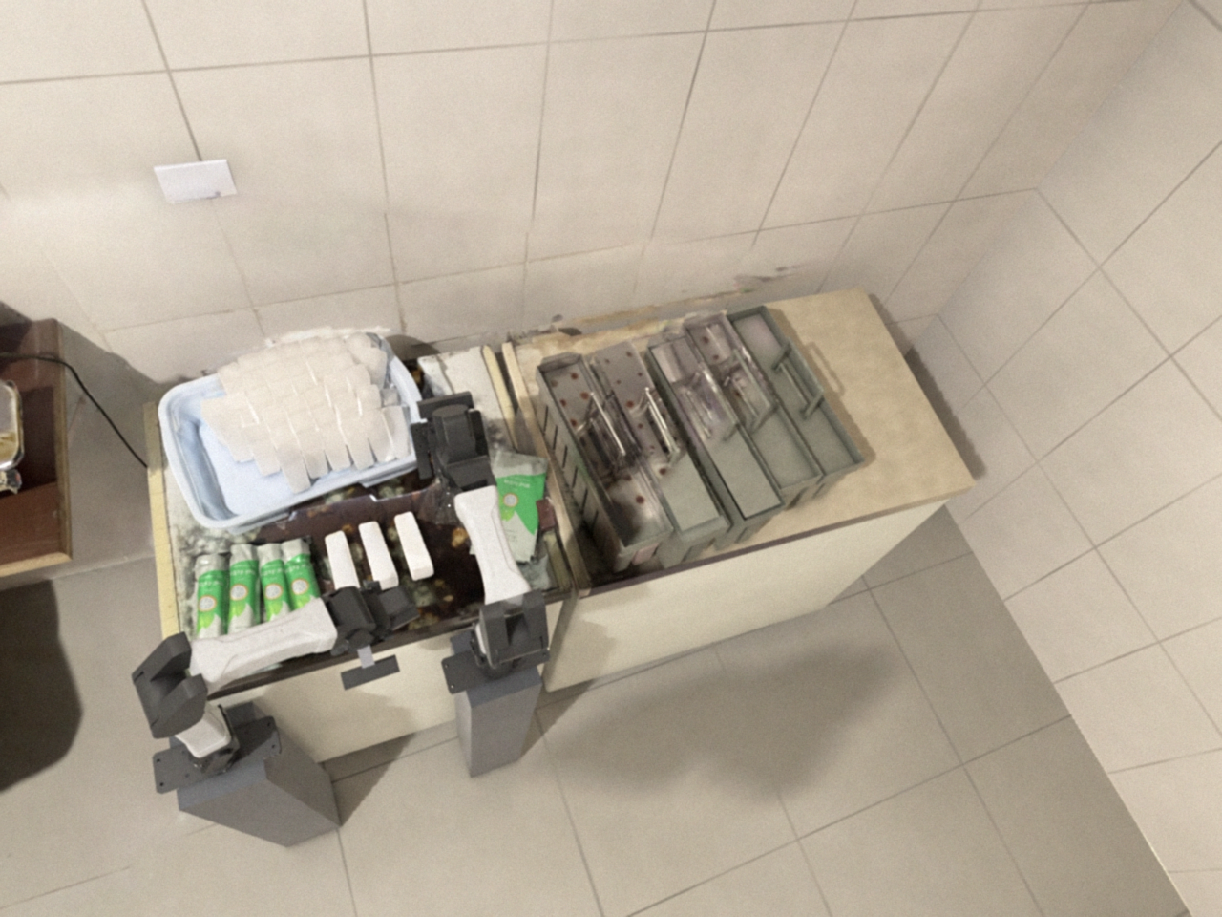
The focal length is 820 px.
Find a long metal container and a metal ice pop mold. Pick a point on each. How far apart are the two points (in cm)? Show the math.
Long metal container: at (691, 491), depth ~ 155.8 cm
Metal ice pop mold: at (594, 512), depth ~ 163.5 cm
Gap across the image ~ 19.3 cm
Depth gap = 163.5 - 155.8 = 7.7 cm
Distance = sqrt(gap across the image**2 + depth gap**2) = sqrt(19.3**2 + 7.7**2) = 20.8 cm
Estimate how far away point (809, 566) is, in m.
2.132
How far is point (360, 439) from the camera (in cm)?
162.1
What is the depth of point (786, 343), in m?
1.711
